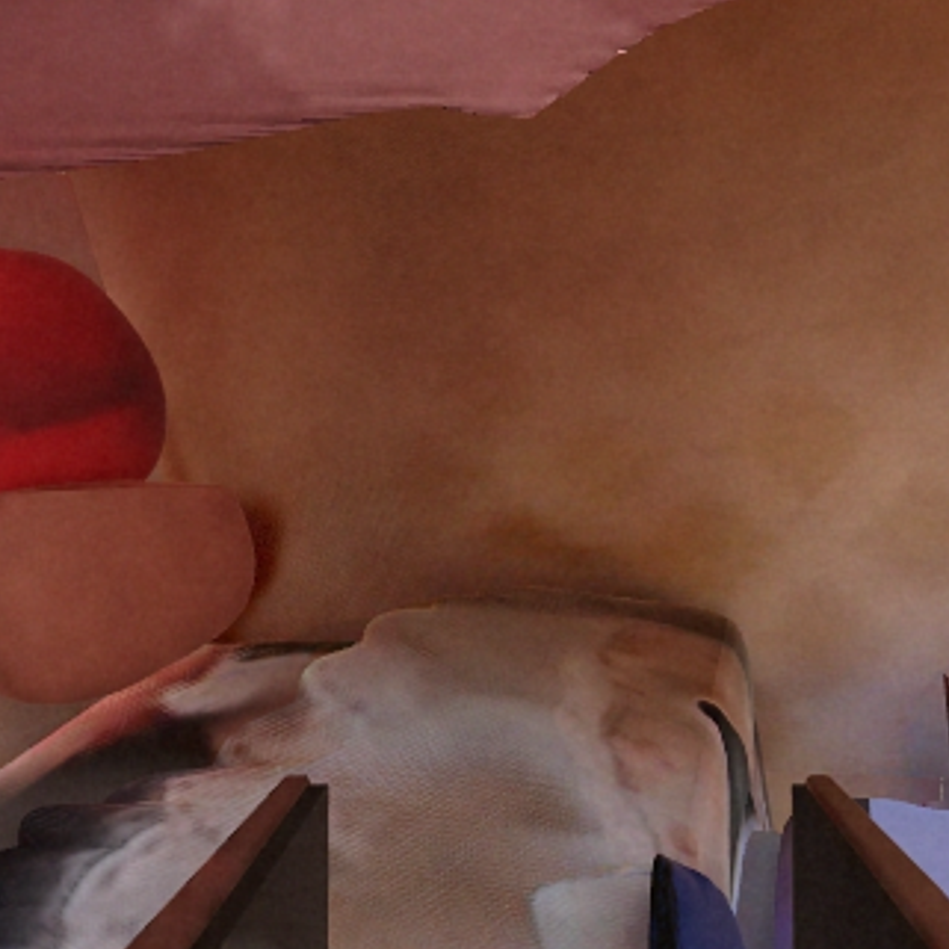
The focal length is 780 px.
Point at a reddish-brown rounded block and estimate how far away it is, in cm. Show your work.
Location: (66, 580)
Edge pixels: (75, 482), (99, 697)
Size in pixels = √((99 − 75)² + (697 − 482)²) = 216 px
Physical size ≈ 10.5 cm
Depth = focal length × physical size / size in pixels = 780 × 10.5 / 216 = 37.9 cm
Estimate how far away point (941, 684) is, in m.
0.41
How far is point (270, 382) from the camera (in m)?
0.49
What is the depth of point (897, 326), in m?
0.37
